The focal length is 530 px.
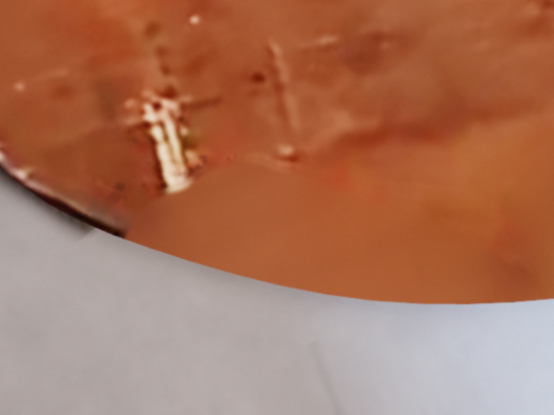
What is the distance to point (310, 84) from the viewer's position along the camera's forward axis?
0.178m

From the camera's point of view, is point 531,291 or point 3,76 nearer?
point 531,291

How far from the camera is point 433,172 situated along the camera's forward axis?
0.171 meters

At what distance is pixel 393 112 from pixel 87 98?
102 millimetres

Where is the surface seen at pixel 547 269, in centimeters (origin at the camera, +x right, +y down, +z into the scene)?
(8.7, 2.0, 16.4)

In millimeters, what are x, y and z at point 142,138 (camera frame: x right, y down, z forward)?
(-44, -23, 182)

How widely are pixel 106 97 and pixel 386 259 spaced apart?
0.352ft

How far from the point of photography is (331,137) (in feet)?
0.576

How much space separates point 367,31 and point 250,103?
0.046 metres

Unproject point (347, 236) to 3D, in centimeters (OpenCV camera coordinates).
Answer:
(2.3, 1.0, 17.2)

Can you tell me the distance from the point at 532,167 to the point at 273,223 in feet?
0.282

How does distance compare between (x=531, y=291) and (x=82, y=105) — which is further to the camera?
(x=82, y=105)

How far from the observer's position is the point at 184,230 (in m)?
0.178

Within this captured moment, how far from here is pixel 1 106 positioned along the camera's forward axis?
7.43 inches

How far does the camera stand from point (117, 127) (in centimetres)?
18.4

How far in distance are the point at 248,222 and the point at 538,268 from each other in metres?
0.095

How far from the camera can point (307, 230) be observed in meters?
0.173

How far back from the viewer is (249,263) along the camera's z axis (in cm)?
17.4

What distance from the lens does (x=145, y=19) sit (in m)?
0.186

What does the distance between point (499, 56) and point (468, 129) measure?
0.087 ft
